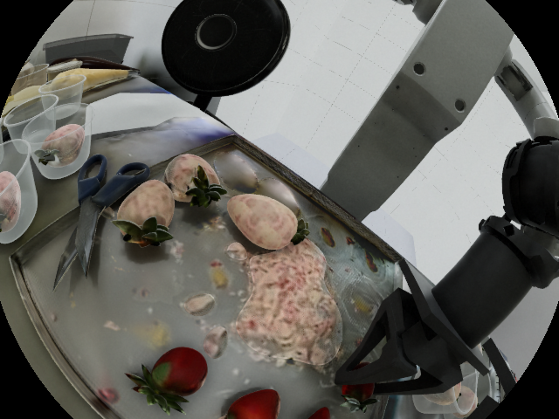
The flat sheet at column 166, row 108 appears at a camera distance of 310 mm.
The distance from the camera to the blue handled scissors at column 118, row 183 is 150 mm.
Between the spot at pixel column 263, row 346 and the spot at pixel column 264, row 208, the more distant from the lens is the spot at pixel column 264, row 208.
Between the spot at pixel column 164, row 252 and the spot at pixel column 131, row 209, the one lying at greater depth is the spot at pixel column 164, row 252.
